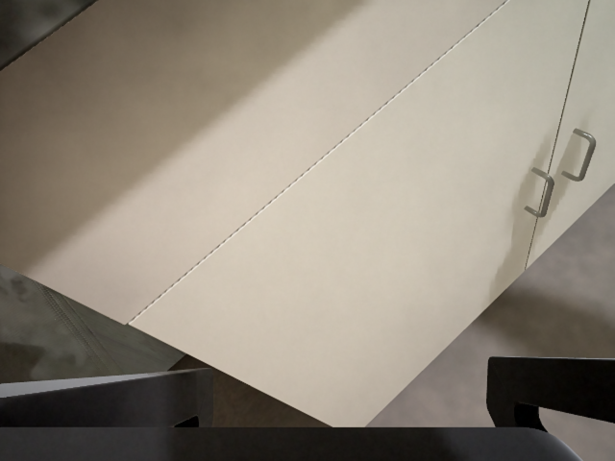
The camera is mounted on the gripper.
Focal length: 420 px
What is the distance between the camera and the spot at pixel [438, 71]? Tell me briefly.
The spot at pixel [438, 71] sits 345 mm from the camera.
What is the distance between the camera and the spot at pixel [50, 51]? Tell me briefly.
The spot at pixel [50, 51] sits 179 mm from the camera.
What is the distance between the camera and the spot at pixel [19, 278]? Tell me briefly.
The spot at pixel [19, 278] sits 777 mm from the camera.
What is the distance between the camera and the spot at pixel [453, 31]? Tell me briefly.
The spot at pixel [453, 31] sits 327 mm from the camera.
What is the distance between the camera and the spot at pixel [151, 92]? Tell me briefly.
The spot at pixel [151, 92] sits 214 mm from the camera.
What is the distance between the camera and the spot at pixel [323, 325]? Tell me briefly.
The spot at pixel [323, 325] sits 486 mm from the camera.
